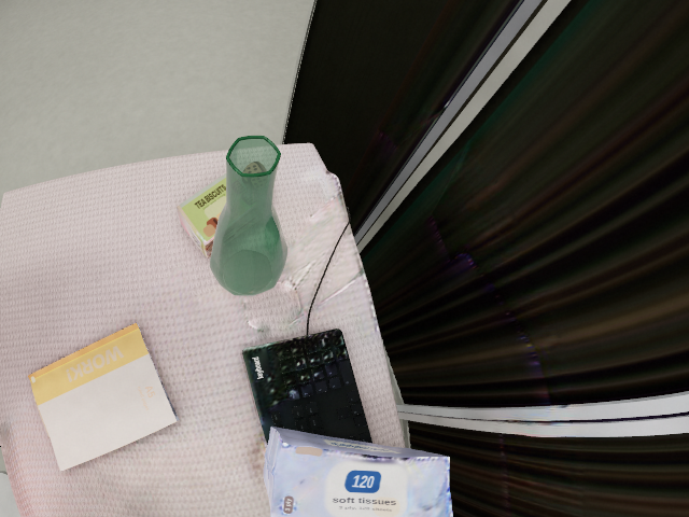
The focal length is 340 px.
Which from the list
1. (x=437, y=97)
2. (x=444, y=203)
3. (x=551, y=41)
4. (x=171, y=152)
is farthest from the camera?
(x=171, y=152)

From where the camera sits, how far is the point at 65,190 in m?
0.433

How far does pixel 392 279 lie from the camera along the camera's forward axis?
98.6 centimetres

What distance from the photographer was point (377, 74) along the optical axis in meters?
0.660

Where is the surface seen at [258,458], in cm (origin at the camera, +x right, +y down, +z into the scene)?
(-11.5, 26.9, 39.0)

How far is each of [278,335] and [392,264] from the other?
569mm

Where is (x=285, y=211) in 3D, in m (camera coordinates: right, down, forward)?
(-0.094, -0.075, 0.531)

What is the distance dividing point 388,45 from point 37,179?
158.0 cm

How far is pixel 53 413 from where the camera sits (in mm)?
314

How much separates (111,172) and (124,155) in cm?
101.2

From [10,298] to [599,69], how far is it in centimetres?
92.2

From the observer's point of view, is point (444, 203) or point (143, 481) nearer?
point (143, 481)

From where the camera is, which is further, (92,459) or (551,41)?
(551,41)

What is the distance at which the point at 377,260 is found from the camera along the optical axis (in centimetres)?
105.6

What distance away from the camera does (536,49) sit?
1.254 ft

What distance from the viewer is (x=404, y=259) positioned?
0.900m

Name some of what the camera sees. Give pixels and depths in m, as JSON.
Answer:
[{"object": "black keyboard", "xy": [292, 393], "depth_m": 0.419}, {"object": "notebook", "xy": [122, 393], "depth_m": 0.361}, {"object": "green translucent container", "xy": [251, 184], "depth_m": 0.240}]

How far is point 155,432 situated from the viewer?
1.191 ft
